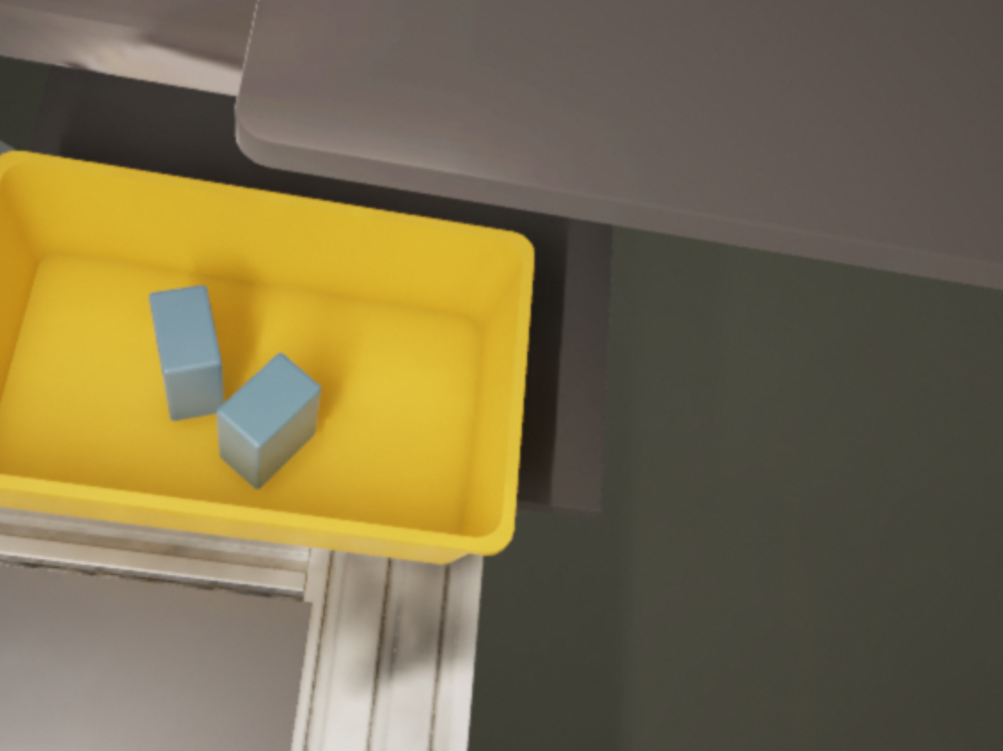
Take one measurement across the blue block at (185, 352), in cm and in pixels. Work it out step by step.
Actual size ≈ 2.7 cm
Edges: (160, 357), (218, 347)
Size in the image = √((218 − 160)² + (357 − 347)²) = 59 px
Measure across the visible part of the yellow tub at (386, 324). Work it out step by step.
Actual size ≈ 17.1 cm
Edges: (202, 532), (258, 190)
Size in the image = √((258 − 202)² + (532 − 190)²) = 347 px
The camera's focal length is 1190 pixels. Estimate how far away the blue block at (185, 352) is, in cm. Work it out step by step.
Depth = focal length × actual size ÷ size in the image = 1190 × 2.7 ÷ 59 = 54.5 cm
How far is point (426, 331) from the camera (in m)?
0.660
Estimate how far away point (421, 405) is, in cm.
64.1
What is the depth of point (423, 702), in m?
0.585
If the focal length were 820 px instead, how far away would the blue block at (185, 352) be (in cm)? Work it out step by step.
Depth = focal length × actual size ÷ size in the image = 820 × 2.7 ÷ 59 = 37.5 cm
